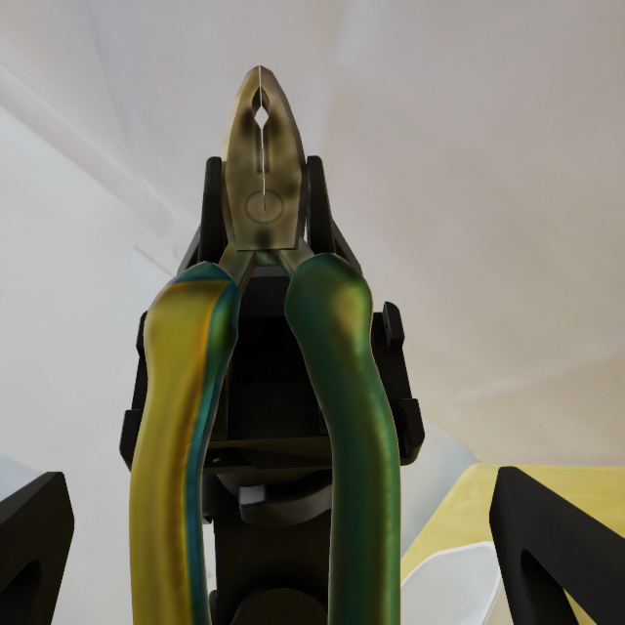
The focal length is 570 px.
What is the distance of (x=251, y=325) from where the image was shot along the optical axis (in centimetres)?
20.9

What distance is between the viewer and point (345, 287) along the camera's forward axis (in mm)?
134

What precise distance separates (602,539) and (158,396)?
8.6 cm

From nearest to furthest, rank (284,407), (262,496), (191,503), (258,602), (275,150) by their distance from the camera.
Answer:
1. (191,503)
2. (275,150)
3. (284,407)
4. (262,496)
5. (258,602)

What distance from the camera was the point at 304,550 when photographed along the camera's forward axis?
254mm

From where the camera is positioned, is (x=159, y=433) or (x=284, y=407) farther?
(x=284, y=407)

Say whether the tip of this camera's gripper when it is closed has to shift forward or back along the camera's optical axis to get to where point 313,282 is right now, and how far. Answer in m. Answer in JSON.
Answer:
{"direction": "forward", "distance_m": 0.025}

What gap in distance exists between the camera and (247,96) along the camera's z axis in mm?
153

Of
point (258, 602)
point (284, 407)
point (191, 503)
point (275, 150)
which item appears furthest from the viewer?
point (258, 602)

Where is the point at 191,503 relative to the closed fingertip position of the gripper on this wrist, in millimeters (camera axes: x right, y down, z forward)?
(-20, 5, 9)

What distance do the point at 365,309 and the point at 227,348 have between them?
0.109 ft

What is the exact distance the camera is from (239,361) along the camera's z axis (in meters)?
0.219

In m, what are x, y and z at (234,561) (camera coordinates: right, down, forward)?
(-0.034, 0.110, 0.253)

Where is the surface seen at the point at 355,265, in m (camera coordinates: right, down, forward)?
(0.015, -0.017, 0.201)

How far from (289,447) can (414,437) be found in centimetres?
4.2

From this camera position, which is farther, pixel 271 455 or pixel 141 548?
pixel 271 455

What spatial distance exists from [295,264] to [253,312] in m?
0.073

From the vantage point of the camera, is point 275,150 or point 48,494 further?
point 275,150

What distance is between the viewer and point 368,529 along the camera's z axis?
0.116 metres

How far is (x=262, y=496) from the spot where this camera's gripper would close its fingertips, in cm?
11.1

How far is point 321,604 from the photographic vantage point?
249 mm

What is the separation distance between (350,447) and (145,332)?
0.174 ft

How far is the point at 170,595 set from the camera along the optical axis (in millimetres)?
110

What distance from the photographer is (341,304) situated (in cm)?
13.2

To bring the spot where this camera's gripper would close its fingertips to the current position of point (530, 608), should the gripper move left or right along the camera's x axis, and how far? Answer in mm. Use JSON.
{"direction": "right", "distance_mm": 41}

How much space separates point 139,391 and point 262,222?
101mm

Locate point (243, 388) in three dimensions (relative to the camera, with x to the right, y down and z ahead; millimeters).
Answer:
(-22, 25, 187)
